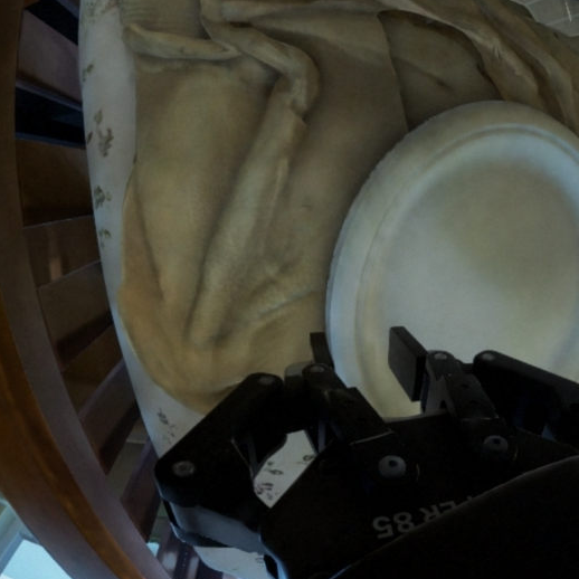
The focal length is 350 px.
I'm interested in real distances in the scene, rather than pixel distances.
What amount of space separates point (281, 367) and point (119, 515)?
0.204 meters

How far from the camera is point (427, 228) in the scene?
0.641 ft

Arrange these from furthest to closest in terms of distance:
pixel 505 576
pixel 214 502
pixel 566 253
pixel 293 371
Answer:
pixel 566 253
pixel 293 371
pixel 214 502
pixel 505 576

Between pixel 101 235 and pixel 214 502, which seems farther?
pixel 101 235

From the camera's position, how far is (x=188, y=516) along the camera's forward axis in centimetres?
7.0

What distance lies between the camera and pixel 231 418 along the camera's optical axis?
0.307 feet

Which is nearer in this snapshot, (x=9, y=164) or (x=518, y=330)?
(x=9, y=164)

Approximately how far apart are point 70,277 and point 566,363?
402mm

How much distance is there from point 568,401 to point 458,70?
0.645ft

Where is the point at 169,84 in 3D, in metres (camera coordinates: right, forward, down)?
(-0.073, 0.175, -0.122)

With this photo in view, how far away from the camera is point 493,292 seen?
0.209 m

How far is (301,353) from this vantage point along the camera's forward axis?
0.204 meters

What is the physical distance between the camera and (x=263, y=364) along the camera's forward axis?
0.675 feet

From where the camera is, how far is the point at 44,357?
0.188 meters

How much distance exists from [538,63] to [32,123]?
0.926 m

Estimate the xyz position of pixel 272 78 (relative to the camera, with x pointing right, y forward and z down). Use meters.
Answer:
(-0.010, 0.169, -0.117)

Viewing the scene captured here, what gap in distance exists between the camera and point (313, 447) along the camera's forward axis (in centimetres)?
11.3

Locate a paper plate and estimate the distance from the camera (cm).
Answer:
(439, 119), 16.1 cm
